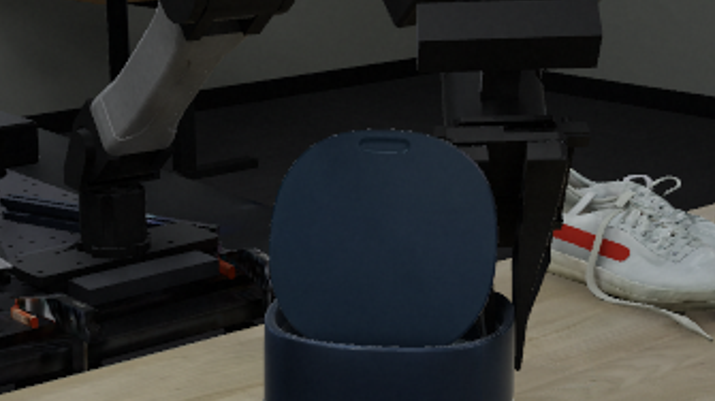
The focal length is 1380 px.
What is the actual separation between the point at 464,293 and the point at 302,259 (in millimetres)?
83

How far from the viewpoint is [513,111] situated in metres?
0.75

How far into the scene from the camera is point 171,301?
49.38 inches

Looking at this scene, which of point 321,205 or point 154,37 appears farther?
point 154,37

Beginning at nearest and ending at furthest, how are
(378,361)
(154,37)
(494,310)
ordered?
(378,361) → (494,310) → (154,37)

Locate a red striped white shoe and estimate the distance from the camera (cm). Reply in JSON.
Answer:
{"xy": [654, 276], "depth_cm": 117.6}

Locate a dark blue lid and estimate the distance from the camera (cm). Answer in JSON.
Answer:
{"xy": [376, 293], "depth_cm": 69.4}

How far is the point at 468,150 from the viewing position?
0.71 m

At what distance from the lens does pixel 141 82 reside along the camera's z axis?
113.8cm

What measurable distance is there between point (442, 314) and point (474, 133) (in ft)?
0.32

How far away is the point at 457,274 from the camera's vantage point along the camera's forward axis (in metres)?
0.69

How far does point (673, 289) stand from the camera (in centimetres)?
116.1

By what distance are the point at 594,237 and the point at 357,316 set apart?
1.874 feet

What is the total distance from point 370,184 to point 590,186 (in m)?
0.70

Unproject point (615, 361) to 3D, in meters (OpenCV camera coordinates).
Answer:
(0.195, 0.122, 1.059)

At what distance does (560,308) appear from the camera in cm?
117.7

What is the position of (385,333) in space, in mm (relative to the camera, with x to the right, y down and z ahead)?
(14, 67, 691)

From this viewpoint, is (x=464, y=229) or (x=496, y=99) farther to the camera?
(x=496, y=99)

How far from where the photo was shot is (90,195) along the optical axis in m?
1.25
